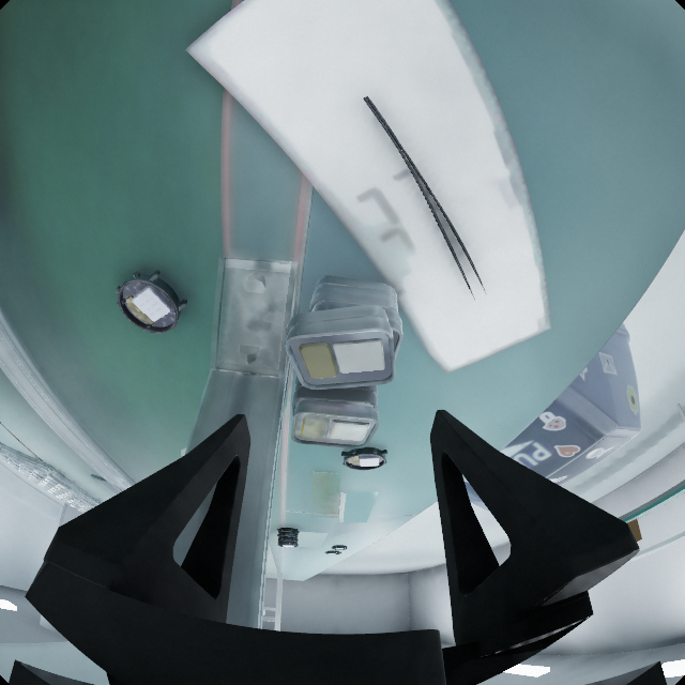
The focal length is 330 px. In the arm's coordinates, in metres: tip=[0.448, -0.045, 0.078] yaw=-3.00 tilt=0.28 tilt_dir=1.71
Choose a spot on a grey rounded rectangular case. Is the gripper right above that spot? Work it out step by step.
Grey rounded rectangular case: pixel (311, 359)
Spot straight below the gripper: (340, 356)
Gap right in the image ≈ -0.013 m
Gap up in the image ≈ -0.003 m
Image right, in the arm's axes = (cos(yaw), sin(yaw)) = (cos(-3.00), sin(-3.00)) = (-0.990, -0.141)
Image up, in the arm's axes = (-sin(yaw), cos(yaw)) = (0.141, -0.990)
Move = gap right × image right + gap up × image up = -0.013 × (-0.990, -0.141) + (-0.003) × (0.141, -0.990) = (0.012, 0.005) m
New position = tip + move = (0.448, -0.045) + (0.012, 0.005) = (0.460, -0.040) m
Distance to move = √(0.012² + 0.005²) = 0.013 m
Lined up (within 0.02 m)? 0.013 < 0.02, so yes
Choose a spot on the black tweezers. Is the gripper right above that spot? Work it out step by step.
Black tweezers: pixel (424, 194)
Spot straight below the gripper: (340, 356)
Gap right in the image ≈ 0.033 m
Gap up in the image ≈ 0.055 m
Image right, in the arm's axes = (cos(yaw), sin(yaw)) = (cos(-3.00), sin(-3.00)) = (-0.990, -0.141)
Image up, in the arm's axes = (-sin(yaw), cos(yaw)) = (0.141, -0.990)
Move = gap right × image right + gap up × image up = 0.033 × (-0.990, -0.141) + 0.055 × (0.141, -0.990) = (-0.025, -0.059) m
New position = tip + move = (0.448, -0.045) + (-0.025, -0.059) = (0.423, -0.104) m
Distance to move = √((-0.025)² + (-0.059)²) = 0.064 m
Lined up (within 0.02 m)? 0.064 ≥ 0.02, so no
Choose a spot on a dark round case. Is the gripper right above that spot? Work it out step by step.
Dark round case: pixel (161, 305)
Spot straight below the gripper: (340, 356)
Gap right in the image ≈ -0.106 m
Gap up in the image ≈ -0.010 m (as if seen from straight overhead; perspective puts the point's pixel above the landing spot)
Image right, in the arm's axes = (cos(yaw), sin(yaw)) = (cos(-3.00), sin(-3.00)) = (-0.990, -0.141)
Image up, in the arm's axes = (-sin(yaw), cos(yaw)) = (0.141, -0.990)
Move = gap right × image right + gap up × image up = -0.106 × (-0.990, -0.141) + (-0.010) × (0.141, -0.990) = (0.104, 0.025) m
New position = tip + move = (0.448, -0.045) + (0.104, 0.025) = (0.552, -0.020) m
Distance to move = √(0.104² + 0.025²) = 0.107 m
Lined up (within 0.02 m)? 0.107 ≥ 0.02, so no
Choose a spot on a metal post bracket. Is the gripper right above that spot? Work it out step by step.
Metal post bracket: pixel (250, 313)
Spot straight below the gripper: (340, 356)
Gap right in the image ≈ -0.047 m
Gap up in the image ≈ -0.008 m (as if seen from straight overhead; perspective puts the point's pixel above the landing spot)
Image right, in the arm's axes = (cos(yaw), sin(yaw)) = (cos(-3.00), sin(-3.00)) = (-0.990, -0.141)
Image up, in the arm's axes = (-sin(yaw), cos(yaw)) = (0.141, -0.990)
Move = gap right × image right + gap up × image up = -0.047 × (-0.990, -0.141) + (-0.008) × (0.141, -0.990) = (0.045, 0.015) m
New position = tip + move = (0.448, -0.045) + (0.045, 0.015) = (0.493, -0.030) m
Distance to move = √(0.045² + 0.015²) = 0.047 m
Lined up (within 0.02 m)? 0.047 ≥ 0.02, so no
